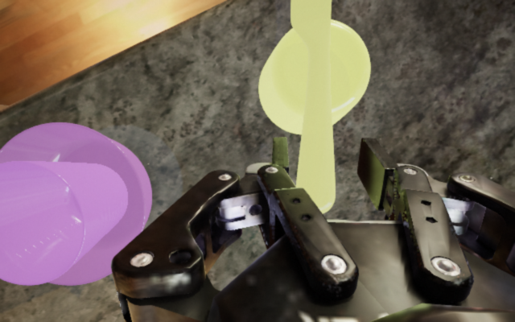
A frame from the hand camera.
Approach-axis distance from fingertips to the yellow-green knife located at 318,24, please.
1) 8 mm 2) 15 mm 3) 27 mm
3
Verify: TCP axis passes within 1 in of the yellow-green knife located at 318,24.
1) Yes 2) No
2
